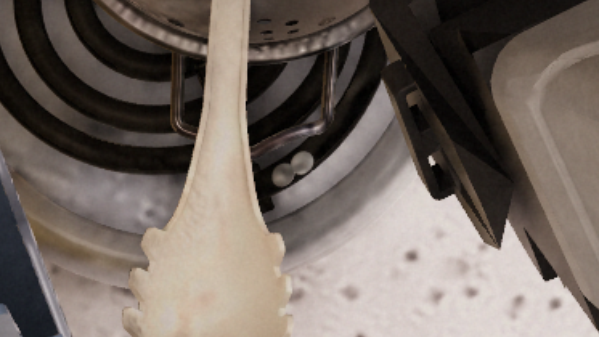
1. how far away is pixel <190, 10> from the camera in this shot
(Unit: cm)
Around 96.3 cm.
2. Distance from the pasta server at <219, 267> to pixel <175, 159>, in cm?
Around 5.1 cm.
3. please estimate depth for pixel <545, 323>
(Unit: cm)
Around 99.0 cm.
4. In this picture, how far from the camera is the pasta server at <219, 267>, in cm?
Around 93.4 cm.
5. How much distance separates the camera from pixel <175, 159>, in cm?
Around 97.7 cm.
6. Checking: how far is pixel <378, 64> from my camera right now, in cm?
Around 98.0 cm.
